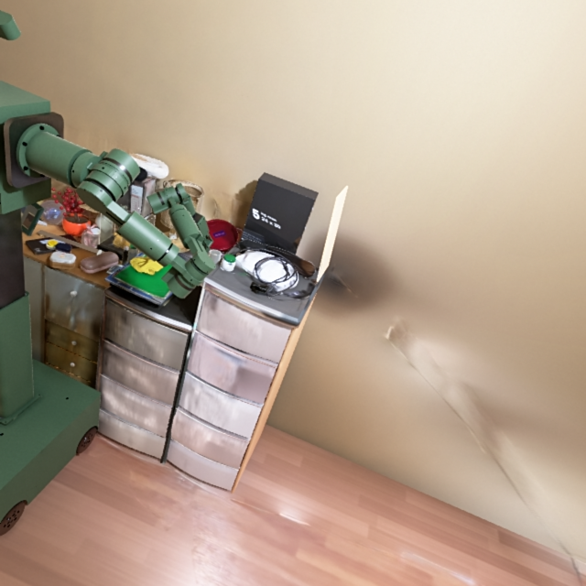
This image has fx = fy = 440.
Q1. Estimate depth: the wooden drawer at x=61, y=355. [centimetres] Round it.
A1. 205

Q2. How far off is the plastic drawer tower at x=236, y=333 from whoever took this picture? [centimetres] Round it.
A2. 162

Q3. Which is closer: the surface at x=460, y=580, the black power cable at x=262, y=287?
A3. black power cable at x=262, y=287

Q4. Quick one: depth of the surface at x=516, y=295? [centimetres] Round it.
A4. 179

Q5. Give me the direct distance from the black packaging at x=278, y=205 to the plastic drawer tower at x=236, y=333. [centimetres] Round it.
A5. 52

Q6. distance the black power cable at x=262, y=287 and the wooden drawer at x=61, y=355
[centimetres] Round it.
A6. 111

